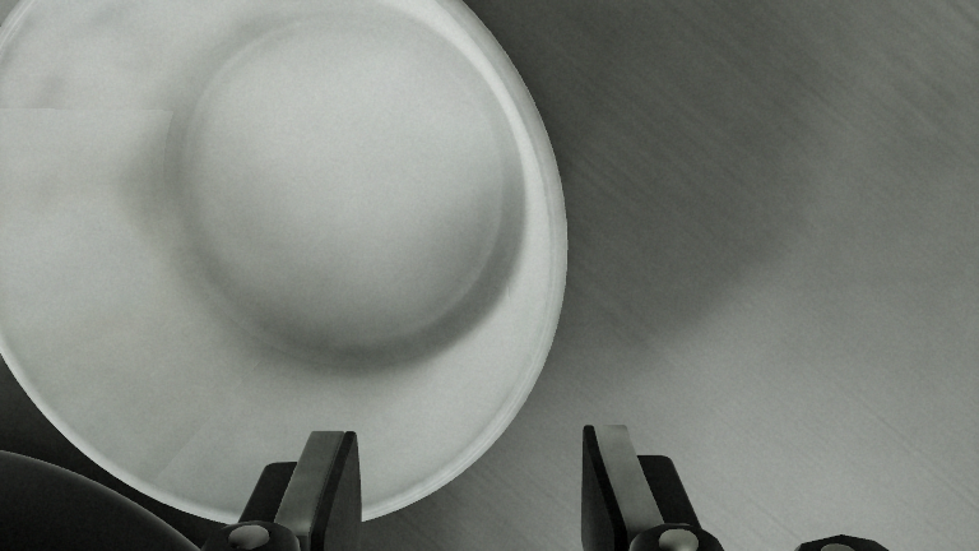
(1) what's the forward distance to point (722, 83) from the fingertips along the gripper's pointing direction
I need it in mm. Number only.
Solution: 100
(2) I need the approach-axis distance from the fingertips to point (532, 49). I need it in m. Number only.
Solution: 0.108
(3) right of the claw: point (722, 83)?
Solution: yes
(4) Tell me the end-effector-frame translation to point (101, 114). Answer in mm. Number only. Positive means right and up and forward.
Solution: (-89, 49, 92)
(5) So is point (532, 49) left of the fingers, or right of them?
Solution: right
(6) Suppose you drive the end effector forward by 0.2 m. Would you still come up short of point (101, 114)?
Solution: no
